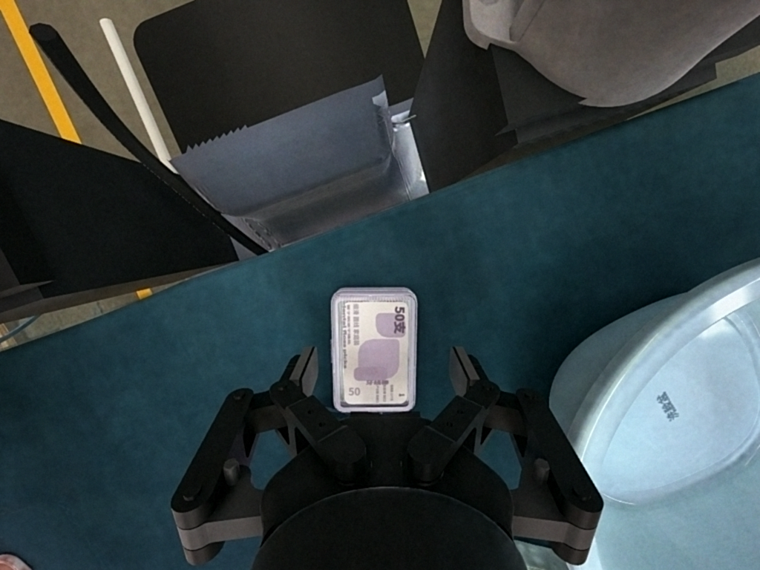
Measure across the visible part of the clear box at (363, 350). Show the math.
Real size: about 5.8 cm
Endpoints: (331, 350), (416, 350)
Size in the image = 416 - 331 = 85 px
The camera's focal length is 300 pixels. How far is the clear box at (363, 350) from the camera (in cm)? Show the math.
Distance = focal length * real size / size in the image = 300 * 5.8 / 85 = 20.5 cm
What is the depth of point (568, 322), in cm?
22.8
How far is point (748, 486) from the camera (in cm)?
23.6
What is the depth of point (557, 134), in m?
0.227
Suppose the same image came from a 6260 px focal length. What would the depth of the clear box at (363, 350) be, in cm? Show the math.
Distance = focal length * real size / size in the image = 6260 * 5.8 / 85 = 427.2 cm
